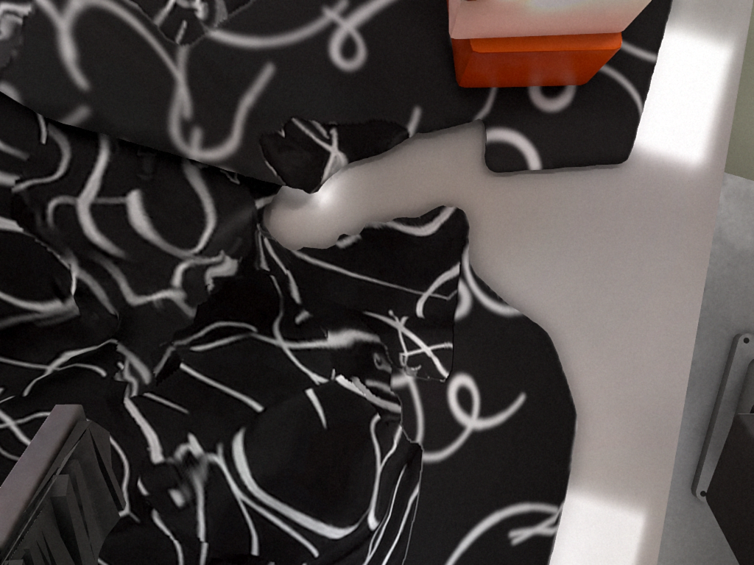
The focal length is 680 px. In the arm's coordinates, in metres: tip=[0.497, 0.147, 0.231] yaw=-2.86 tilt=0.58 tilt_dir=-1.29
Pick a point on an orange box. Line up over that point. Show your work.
Orange box: at (490, 54)
Spot straight below the gripper: (389, 351)
Gap right in the image ~ 0.043 m
Gap up in the image ~ 0.130 m
Image right, in the arm's axes = (cos(yaw), sin(yaw)) = (cos(-2.86), sin(-2.86)) = (-0.961, -0.278)
Image up, in the arm's axes = (-sin(yaw), cos(yaw)) = (0.278, -0.961)
Move = gap right * image right + gap up * image up = 0.043 * (-0.961, -0.278) + 0.130 * (0.278, -0.961) = (-0.005, -0.137) m
Target = tip + move = (0.497, 0.147) + (-0.005, -0.137) = (0.492, 0.010) m
Distance to move = sqrt((-0.005)**2 + (-0.137)**2) = 0.137 m
Lined up already (within 0.02 m)? 0.137 >= 0.02, so no
